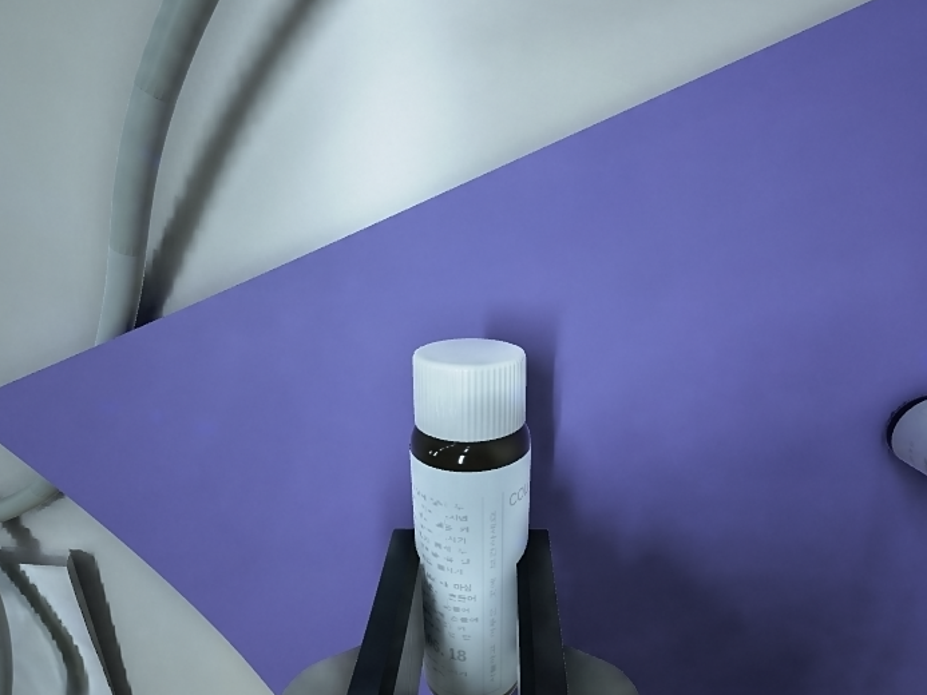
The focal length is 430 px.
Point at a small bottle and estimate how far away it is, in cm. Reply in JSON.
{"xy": [468, 385], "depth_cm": 7.2}
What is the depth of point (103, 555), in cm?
15.8
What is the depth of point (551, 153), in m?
0.114
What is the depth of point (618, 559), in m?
0.158
